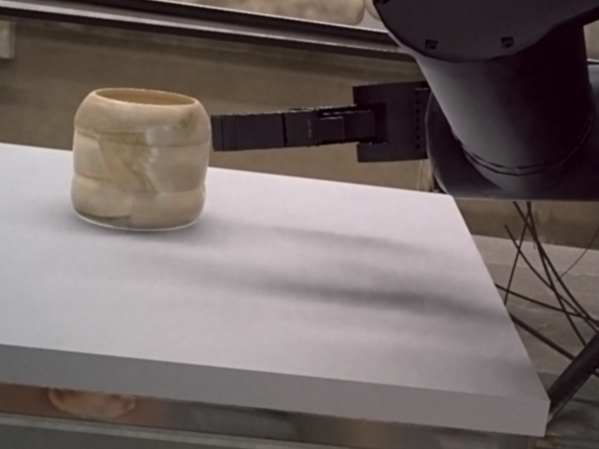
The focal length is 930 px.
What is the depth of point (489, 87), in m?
0.378
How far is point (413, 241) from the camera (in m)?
0.787
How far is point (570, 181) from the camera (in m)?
0.502
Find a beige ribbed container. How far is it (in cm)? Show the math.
Position in the image: (139, 176)
Endpoints: (72, 155), (207, 164)
Size in the image = √((207 − 72)² + (164 − 155)²) = 135 px
Real size ≈ 10.4 cm
Depth = focal length × real size / size in the image = 930 × 10.4 / 135 = 71.6 cm
